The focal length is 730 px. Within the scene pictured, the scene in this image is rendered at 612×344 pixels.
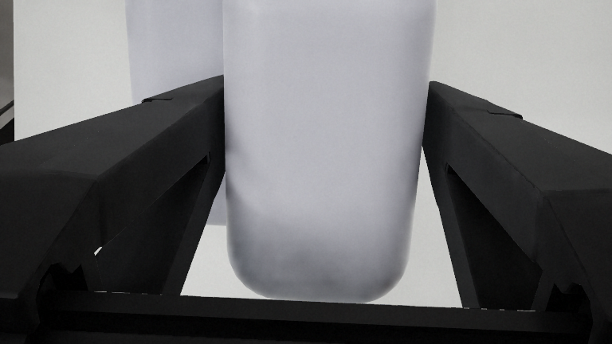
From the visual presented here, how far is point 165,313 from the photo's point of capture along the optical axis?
3.54 inches

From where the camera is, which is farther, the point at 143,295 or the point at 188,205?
the point at 188,205

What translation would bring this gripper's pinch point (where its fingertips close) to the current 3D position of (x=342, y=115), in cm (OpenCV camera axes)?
(0.2, 0.7, -2.9)

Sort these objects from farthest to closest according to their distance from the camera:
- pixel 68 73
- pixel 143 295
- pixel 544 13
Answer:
1. pixel 68 73
2. pixel 544 13
3. pixel 143 295

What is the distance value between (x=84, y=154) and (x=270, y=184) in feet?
0.143

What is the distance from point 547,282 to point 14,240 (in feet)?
0.219

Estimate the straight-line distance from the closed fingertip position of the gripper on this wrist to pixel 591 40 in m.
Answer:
0.137

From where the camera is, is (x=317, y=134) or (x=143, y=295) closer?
(x=143, y=295)

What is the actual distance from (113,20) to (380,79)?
164 mm

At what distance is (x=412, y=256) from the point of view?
30.1cm

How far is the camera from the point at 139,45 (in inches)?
6.84

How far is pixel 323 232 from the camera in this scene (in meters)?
0.144

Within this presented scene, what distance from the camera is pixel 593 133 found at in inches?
10.71

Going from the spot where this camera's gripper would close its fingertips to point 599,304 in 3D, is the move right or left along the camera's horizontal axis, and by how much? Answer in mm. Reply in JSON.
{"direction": "right", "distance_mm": 28}

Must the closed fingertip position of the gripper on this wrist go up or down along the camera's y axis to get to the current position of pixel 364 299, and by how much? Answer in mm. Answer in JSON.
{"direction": "down", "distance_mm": 44}

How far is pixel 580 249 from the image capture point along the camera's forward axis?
86mm

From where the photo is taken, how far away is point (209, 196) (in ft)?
0.491

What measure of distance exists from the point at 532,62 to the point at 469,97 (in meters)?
0.128

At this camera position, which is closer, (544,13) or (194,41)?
(194,41)

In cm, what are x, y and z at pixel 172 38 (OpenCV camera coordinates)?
(-3.1, -3.1, 17.1)

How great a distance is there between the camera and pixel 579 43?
258mm

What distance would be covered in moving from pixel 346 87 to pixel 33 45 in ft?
0.597

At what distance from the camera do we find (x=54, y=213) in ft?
0.295

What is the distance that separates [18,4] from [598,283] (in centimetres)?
24.1

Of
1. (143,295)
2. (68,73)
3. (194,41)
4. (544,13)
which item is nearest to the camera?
(143,295)

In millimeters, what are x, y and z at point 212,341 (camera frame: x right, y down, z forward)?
(-11, 20, 87)

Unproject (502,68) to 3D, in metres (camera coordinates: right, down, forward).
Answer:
(0.071, -0.037, 0.264)
